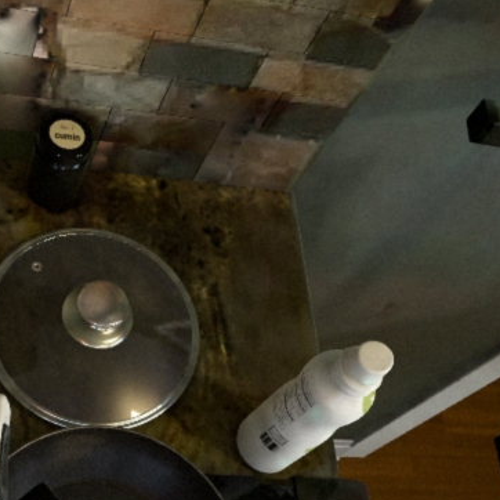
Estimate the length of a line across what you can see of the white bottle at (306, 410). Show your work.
True size ≈ 5.1 cm
Edges: (284, 384), (328, 437)
Size in pixels = sqrt((328 - 284)^2 + (437 - 384)^2) = 69 px
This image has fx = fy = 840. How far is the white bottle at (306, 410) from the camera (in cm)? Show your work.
Distance from the camera = focal length * true size / size in pixels = 840 * 5.1 / 69 = 62.1 cm
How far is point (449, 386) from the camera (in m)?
1.415
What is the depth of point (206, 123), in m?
0.772
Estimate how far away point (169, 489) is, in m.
0.617
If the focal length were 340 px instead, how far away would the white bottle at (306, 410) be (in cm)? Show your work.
Distance from the camera = focal length * true size / size in pixels = 340 * 5.1 / 69 = 25.1 cm
